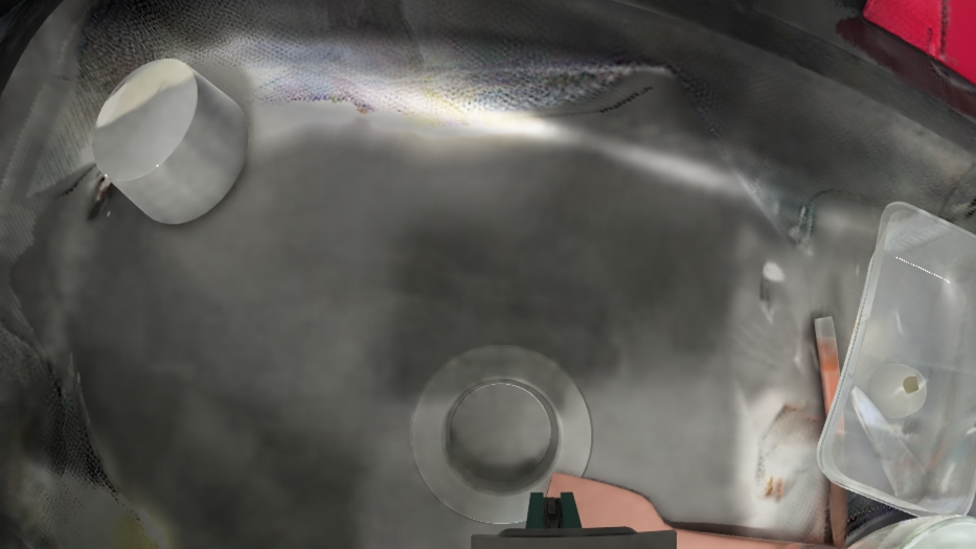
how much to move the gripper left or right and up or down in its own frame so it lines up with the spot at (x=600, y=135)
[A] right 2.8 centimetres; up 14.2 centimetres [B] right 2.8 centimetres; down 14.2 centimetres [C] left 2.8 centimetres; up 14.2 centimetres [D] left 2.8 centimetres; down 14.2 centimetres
A
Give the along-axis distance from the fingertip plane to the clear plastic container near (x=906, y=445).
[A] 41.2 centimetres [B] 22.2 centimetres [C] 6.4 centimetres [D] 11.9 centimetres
C
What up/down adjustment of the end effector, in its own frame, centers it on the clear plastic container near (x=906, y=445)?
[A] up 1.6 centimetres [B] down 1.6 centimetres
B
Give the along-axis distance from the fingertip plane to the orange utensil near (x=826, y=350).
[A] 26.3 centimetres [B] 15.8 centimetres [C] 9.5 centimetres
C
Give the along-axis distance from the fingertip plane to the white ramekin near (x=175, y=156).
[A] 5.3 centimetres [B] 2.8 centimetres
A
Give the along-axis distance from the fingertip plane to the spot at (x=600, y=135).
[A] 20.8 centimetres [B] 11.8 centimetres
B
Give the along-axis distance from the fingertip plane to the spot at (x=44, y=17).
1.3 centimetres
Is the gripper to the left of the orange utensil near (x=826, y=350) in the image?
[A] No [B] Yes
B
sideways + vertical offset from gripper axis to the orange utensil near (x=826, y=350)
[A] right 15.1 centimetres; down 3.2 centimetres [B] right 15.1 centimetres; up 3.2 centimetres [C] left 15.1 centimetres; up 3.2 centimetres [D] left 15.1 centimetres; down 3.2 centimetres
B
